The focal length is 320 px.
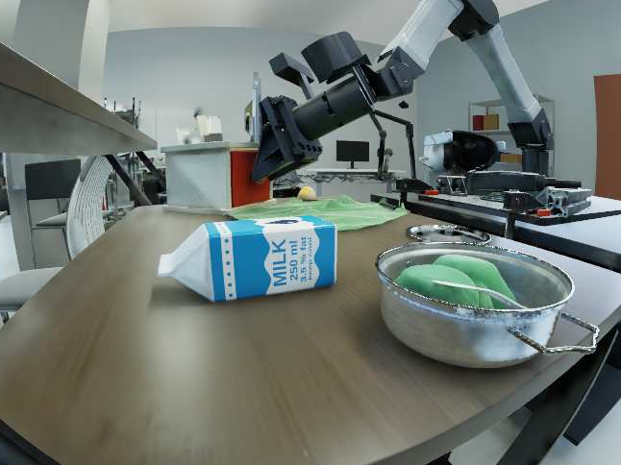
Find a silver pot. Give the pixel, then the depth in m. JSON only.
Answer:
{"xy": [476, 338], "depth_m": 0.102}

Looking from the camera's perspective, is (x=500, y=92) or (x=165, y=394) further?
(x=500, y=92)

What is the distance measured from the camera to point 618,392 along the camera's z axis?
1.968 ft

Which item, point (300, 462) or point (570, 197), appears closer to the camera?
point (300, 462)

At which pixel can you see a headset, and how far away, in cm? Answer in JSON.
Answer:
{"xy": [455, 144], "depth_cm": 70.4}

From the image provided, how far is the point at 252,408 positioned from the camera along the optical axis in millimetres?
94

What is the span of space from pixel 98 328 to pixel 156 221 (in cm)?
31.8

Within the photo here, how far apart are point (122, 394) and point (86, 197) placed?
0.942 meters

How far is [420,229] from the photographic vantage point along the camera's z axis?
373 mm

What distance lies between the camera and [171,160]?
1.610 feet

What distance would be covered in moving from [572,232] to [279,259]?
0.397m

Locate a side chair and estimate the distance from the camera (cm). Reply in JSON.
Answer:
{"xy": [63, 172], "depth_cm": 141.6}

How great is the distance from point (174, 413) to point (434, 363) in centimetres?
9.9

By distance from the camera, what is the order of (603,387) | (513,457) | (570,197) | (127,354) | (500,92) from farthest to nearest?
(603,387), (500,92), (570,197), (513,457), (127,354)

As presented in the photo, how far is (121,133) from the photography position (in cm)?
26.4

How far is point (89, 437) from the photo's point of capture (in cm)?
6.8

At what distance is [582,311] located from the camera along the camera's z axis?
143mm

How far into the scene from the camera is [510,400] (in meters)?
0.094

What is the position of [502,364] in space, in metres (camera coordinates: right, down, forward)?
(0.074, 0.050, 0.102)

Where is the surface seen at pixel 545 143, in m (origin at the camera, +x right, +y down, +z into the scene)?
(0.474, -0.177, 0.515)
